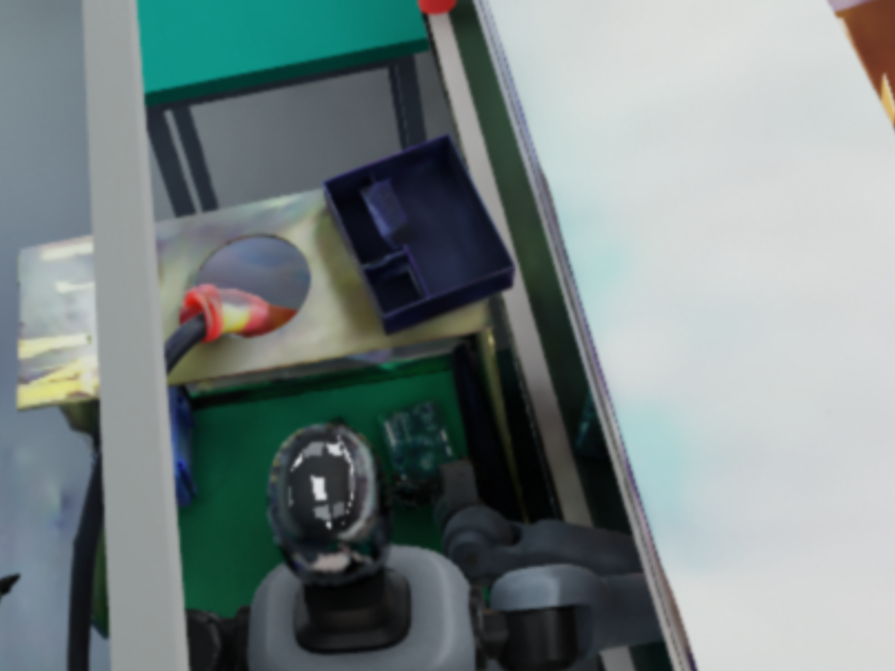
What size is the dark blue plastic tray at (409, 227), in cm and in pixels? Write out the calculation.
Actual span: about 20.2 cm
Opposite edges: (353, 264), (483, 204)
Span in pixels = sqrt((483 - 353)^2 + (264 - 204)^2) = 143 px
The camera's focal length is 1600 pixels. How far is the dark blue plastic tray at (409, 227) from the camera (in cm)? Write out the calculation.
Distance from the camera = focal length * actual span / span in pixels = 1600 * 20.2 / 143 = 226.0 cm
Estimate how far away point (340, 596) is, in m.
1.816
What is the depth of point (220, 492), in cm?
249.9
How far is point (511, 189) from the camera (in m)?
2.898
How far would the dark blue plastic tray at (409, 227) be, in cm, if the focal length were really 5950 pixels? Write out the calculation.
Distance from the camera = focal length * actual span / span in pixels = 5950 * 20.2 / 143 = 840.5 cm
